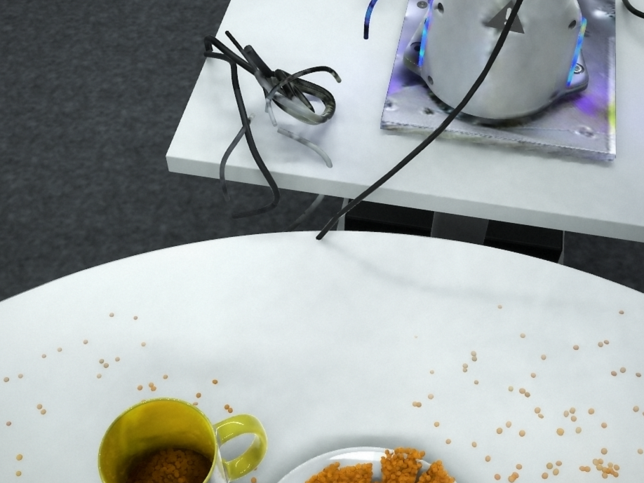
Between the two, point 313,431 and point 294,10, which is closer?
point 313,431

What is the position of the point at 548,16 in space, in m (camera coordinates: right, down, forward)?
(0.204, -0.203, 0.772)

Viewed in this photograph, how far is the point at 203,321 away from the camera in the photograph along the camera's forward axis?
0.766 meters

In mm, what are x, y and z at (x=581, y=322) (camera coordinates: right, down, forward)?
(231, 72, 766)

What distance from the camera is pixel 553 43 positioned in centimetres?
80.2

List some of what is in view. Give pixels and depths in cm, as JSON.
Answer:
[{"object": "mug", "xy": [132, 449], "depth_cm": 64.0}, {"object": "plate", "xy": [313, 465], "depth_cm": 66.5}]

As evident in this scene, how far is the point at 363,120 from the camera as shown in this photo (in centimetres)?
87.7

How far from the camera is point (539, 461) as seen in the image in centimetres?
68.7

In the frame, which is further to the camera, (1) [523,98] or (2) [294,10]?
(2) [294,10]

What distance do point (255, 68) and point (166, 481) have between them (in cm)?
41.1

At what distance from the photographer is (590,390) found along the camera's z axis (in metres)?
0.725

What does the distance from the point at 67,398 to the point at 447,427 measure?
1.041 ft

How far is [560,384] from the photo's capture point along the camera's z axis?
2.390 feet

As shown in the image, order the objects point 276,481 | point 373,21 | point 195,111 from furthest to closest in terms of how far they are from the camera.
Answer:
point 373,21, point 195,111, point 276,481

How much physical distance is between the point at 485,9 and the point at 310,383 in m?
0.366

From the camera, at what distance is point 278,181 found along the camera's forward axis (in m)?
0.844

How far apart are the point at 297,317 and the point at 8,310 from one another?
0.262m

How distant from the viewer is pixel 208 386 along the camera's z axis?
2.384 feet
